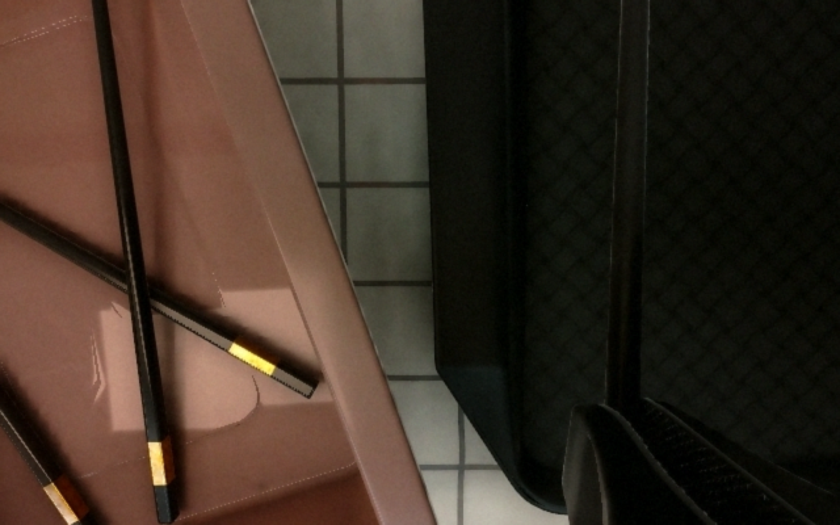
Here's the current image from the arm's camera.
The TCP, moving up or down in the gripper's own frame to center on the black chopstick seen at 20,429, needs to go 0.060 meters down.
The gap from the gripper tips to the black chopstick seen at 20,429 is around 0.230 meters.
